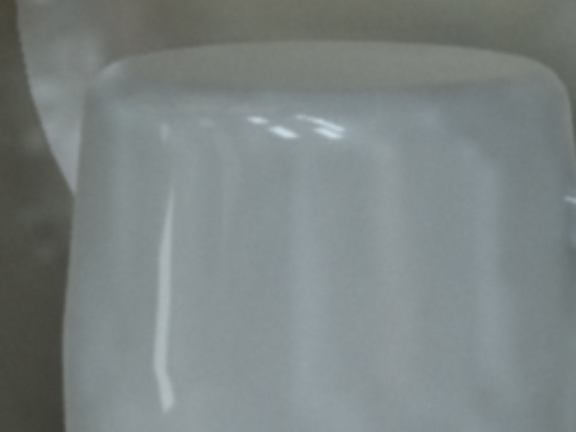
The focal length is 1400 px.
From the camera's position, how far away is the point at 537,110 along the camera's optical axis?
145 millimetres

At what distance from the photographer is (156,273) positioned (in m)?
0.14

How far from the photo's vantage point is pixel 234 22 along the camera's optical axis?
205 millimetres

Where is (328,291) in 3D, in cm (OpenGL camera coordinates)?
(0.4, -0.7, -13.8)

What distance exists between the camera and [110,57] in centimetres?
21.5

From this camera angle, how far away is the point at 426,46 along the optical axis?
0.18 meters

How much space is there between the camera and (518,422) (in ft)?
0.47

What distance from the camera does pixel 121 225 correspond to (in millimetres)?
147

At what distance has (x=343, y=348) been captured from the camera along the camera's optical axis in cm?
13.8

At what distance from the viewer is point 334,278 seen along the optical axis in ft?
0.45

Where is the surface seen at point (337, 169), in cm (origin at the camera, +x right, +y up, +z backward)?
(0.5, 0.5, -13.6)
